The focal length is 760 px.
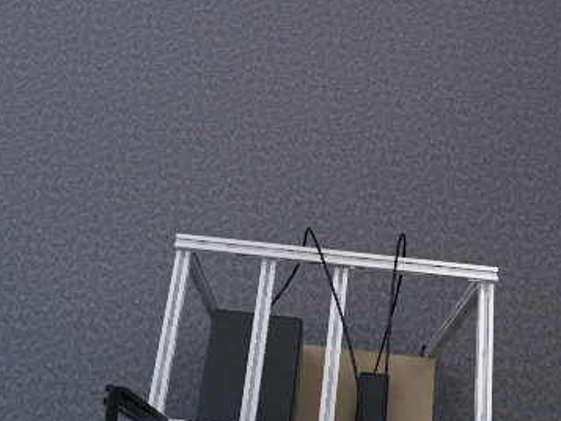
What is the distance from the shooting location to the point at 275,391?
1.30m

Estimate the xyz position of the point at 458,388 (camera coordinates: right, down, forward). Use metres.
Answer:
(0.384, 0.386, 1.638)

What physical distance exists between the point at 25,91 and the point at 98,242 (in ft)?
1.50

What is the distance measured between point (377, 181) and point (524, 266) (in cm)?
39.3

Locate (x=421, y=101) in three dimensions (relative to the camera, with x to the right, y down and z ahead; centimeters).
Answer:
(35.6, -27.5, 190.7)

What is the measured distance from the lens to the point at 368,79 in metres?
1.94

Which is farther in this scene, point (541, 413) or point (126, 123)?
point (126, 123)

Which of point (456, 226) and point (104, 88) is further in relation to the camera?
point (104, 88)

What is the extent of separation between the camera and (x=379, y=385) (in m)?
1.52

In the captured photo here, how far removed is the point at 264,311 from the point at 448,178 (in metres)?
0.89

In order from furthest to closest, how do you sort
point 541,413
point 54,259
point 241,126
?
point 241,126 → point 54,259 → point 541,413

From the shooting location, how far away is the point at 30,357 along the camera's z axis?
169.4cm

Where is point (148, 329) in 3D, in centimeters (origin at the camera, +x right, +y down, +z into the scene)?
(-29.2, 26.3, 170.9)

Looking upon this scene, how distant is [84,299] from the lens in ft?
5.71

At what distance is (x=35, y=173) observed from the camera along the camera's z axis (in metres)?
1.86

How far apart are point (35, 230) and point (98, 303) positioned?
0.24 m

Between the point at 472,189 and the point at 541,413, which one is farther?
the point at 472,189

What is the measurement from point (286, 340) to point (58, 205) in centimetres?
76.4

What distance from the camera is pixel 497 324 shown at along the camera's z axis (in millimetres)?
1688

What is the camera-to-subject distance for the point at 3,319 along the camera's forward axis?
5.669ft

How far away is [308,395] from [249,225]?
1.431ft

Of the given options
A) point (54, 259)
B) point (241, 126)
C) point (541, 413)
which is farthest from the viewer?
point (241, 126)

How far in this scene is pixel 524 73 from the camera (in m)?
1.93
